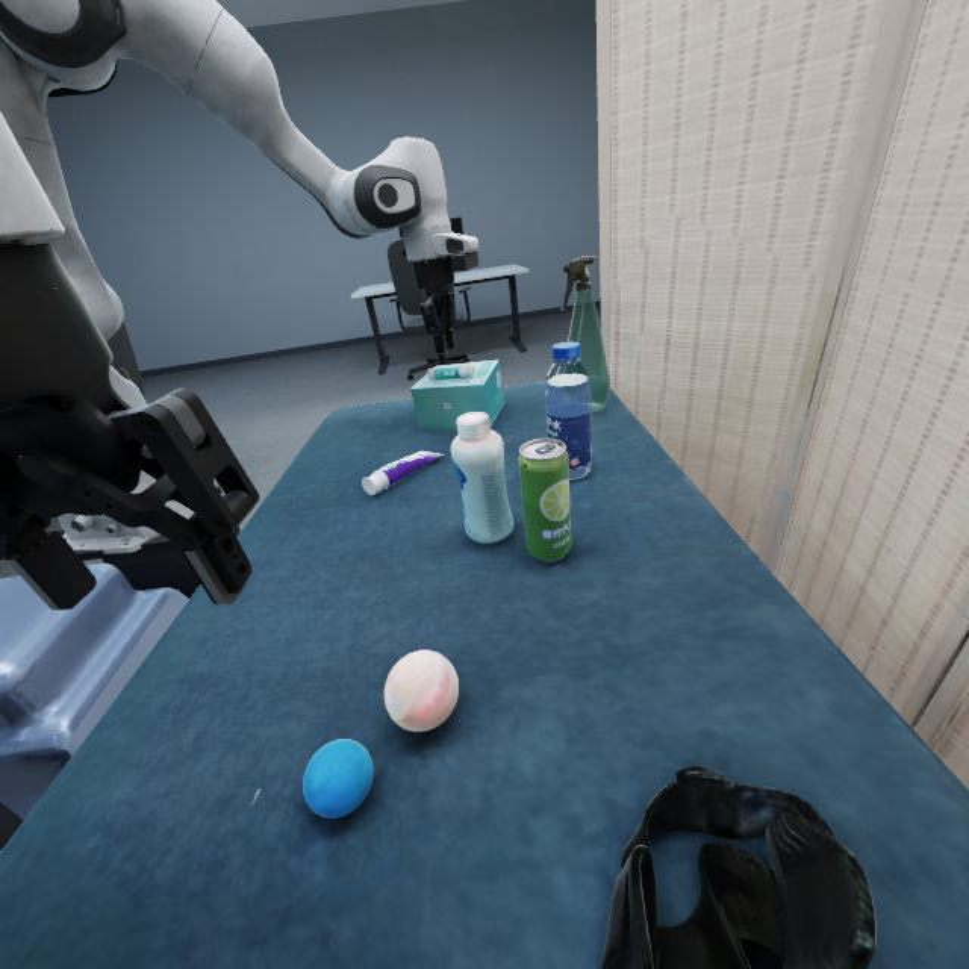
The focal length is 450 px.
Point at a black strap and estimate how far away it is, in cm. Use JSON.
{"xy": [742, 901], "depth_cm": 25.2}
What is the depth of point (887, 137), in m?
0.677
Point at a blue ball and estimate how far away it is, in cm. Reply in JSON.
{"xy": [330, 774], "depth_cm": 32.2}
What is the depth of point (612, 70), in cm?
89.8
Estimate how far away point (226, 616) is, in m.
0.545
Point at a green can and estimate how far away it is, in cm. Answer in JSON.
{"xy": [539, 518], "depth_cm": 52.3}
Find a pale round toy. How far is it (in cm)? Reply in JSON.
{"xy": [411, 694], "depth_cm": 35.7}
